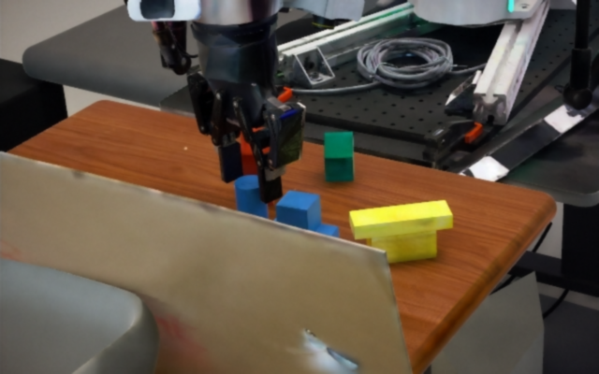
Distance of the green cube near <335, 171> from the lens (centimetres)? Round it. Number only. 121
The yellow rectangular block near <414, 249> — depth (centimetres)? Round it. Number only. 106
How far away does the coiled grey cable near <431, 70> sit from the point where this was shot (centimetres)? Round it. Number only. 148
Quick check: how far is the coiled grey cable near <431, 70> from the green cube near <335, 171> (centimetres)? Round it. Number only. 33
Would you say pixel <89, 143> is behind pixel <538, 323>, depth-wise, from the camera's view? no
